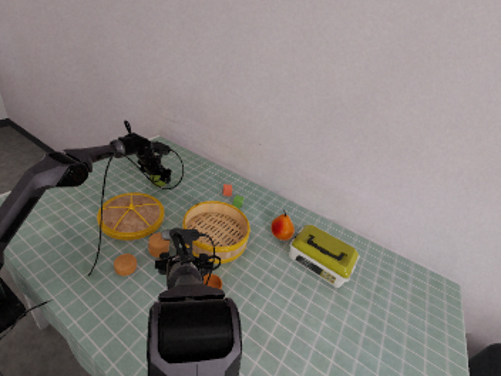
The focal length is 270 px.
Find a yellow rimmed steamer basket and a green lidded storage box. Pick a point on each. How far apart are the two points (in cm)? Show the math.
Yellow rimmed steamer basket: pixel (228, 252), depth ~ 80.1 cm
Green lidded storage box: pixel (342, 264), depth ~ 77.1 cm
Gap in the image plane ~ 32.6 cm
Depth gap = 80.1 - 77.1 = 3.0 cm
Total distance = sqrt(gap in the image plane**2 + depth gap**2) = sqrt(32.6**2 + 3.0**2) = 32.7 cm
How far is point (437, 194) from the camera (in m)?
0.82
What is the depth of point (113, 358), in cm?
57.7
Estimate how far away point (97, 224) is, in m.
0.88
